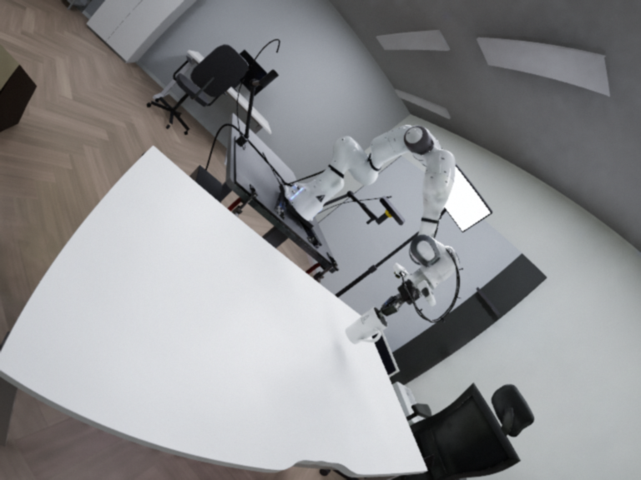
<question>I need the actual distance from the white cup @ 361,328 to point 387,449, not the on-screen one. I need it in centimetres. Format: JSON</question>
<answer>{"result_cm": 40.5}</answer>
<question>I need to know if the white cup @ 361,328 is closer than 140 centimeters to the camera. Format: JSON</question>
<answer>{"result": true}</answer>
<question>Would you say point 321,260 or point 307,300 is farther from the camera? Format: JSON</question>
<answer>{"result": "point 321,260"}</answer>
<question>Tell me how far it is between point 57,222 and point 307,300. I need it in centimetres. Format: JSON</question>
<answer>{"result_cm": 123.7}</answer>
